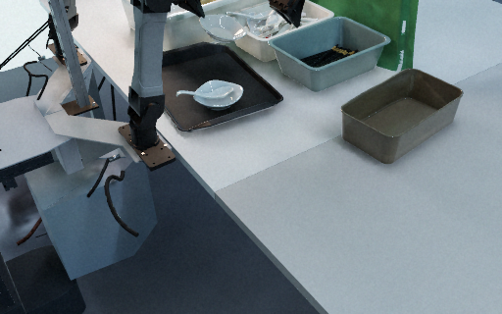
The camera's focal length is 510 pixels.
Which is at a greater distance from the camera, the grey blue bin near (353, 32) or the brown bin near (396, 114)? the grey blue bin
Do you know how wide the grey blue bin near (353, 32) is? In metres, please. 0.31 m
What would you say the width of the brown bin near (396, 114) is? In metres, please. 0.19 m
